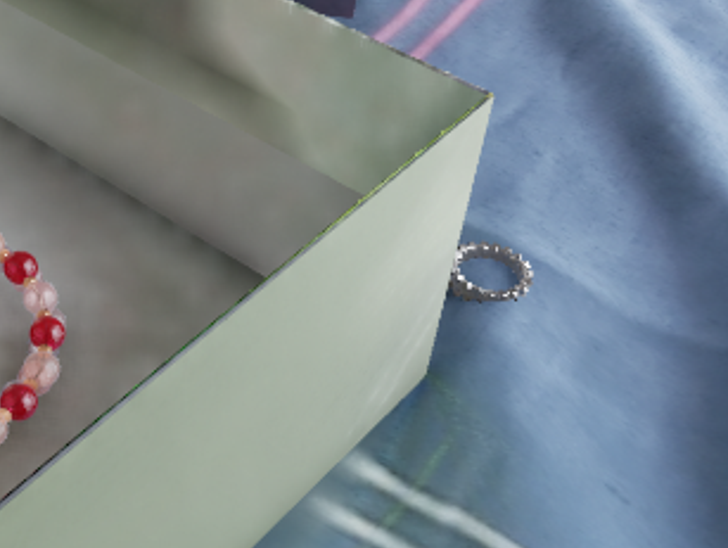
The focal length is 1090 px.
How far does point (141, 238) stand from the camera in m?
0.276

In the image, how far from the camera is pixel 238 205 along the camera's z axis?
268 millimetres

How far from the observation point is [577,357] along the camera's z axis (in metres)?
0.276

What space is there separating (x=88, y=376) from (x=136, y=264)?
0.129ft

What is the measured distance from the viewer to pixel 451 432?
247 mm

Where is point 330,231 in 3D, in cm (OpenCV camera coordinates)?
(-0.6, -0.7, 17.9)

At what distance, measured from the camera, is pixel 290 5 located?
233 mm

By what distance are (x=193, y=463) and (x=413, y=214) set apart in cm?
6.6

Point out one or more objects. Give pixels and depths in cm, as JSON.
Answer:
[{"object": "sparkly silver ring", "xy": [470, 288], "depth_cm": 28.0}]

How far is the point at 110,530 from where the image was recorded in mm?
159

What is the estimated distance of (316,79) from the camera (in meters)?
0.238

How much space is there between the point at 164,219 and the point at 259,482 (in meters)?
0.102

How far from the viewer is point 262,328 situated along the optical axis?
17.3 cm

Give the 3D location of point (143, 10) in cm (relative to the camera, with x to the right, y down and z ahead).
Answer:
(-5.2, -6.2, 25.6)
